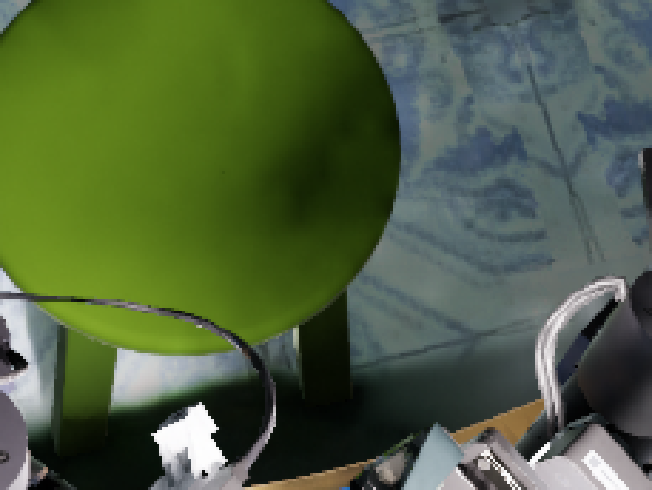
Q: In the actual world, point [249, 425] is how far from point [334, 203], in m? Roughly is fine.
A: 0.3 meters
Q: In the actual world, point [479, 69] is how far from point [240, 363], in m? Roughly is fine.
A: 0.3 meters
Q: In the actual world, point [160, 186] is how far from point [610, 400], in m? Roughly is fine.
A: 0.6 meters
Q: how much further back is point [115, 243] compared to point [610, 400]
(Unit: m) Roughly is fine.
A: 0.5 meters
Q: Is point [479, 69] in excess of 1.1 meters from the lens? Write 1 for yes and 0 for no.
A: 1
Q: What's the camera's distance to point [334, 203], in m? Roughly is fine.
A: 1.7 meters
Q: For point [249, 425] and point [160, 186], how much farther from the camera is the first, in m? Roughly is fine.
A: 0.3 meters
